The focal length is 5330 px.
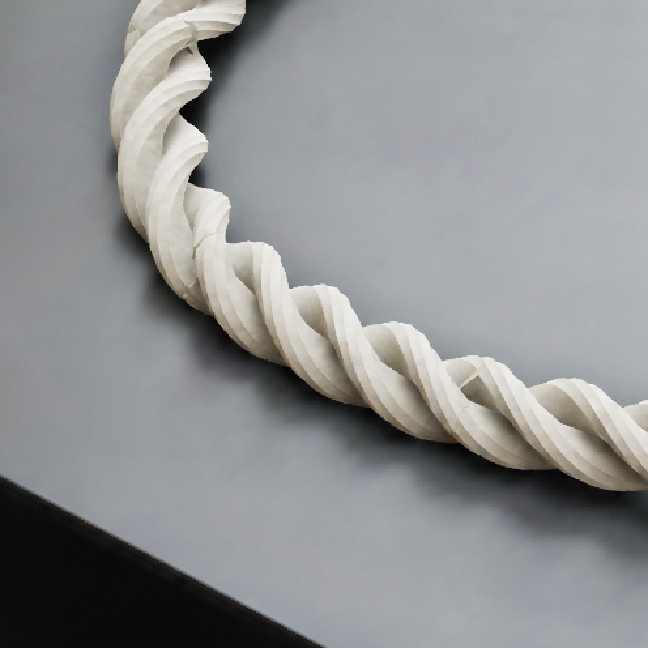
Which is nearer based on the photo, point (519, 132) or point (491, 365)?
point (491, 365)

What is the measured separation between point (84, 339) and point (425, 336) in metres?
0.039

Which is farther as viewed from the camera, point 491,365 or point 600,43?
point 600,43

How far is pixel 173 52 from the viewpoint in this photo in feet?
2.083

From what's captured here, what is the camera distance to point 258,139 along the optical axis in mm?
635

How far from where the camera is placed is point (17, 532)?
604mm

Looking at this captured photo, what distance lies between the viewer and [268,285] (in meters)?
0.604

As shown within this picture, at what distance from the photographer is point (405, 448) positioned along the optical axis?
1.969 ft

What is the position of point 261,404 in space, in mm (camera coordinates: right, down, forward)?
(-7, 9, 606)

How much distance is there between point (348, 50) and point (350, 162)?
19 mm

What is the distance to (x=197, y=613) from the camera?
59.1 cm

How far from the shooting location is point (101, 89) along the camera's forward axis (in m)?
0.642

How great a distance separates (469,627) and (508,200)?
0.065 meters

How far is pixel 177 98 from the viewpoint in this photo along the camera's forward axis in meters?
0.628

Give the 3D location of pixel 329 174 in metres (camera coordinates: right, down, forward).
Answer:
(0.001, -0.018, 0.630)
